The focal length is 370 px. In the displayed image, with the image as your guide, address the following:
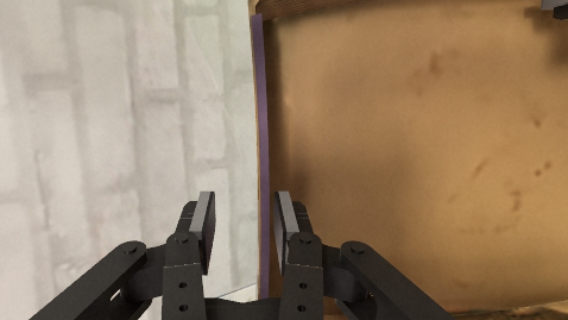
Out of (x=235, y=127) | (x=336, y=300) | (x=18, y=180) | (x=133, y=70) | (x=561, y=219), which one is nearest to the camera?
(x=336, y=300)

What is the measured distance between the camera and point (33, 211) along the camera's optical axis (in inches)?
13.51

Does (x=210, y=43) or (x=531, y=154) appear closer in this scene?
(x=531, y=154)

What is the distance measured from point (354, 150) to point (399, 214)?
5.2 cm

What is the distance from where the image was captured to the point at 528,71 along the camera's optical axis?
0.743 ft

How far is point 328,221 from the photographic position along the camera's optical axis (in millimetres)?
237

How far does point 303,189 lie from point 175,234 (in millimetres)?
104

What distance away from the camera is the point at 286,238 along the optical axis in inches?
5.93

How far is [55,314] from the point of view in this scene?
0.336ft

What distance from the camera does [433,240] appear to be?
248 mm

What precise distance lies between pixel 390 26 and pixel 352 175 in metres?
0.088

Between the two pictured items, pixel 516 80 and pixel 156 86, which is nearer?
pixel 516 80

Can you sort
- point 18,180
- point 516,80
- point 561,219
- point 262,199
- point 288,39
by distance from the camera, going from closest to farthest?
point 262,199 → point 288,39 → point 516,80 → point 561,219 → point 18,180

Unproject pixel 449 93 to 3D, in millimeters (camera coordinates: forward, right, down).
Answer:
(224, 96, -39)

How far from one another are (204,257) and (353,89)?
0.127m

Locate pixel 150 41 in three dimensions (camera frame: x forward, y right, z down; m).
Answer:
(0.385, -0.147, -0.131)

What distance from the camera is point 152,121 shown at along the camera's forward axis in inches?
15.80

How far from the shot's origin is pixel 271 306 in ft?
0.373

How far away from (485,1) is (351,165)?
0.117 m

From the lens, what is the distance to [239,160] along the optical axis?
47.9 centimetres

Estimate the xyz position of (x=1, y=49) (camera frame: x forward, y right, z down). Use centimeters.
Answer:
(30.6, -25.7, -10.0)

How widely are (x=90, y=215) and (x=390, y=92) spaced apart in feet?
1.070
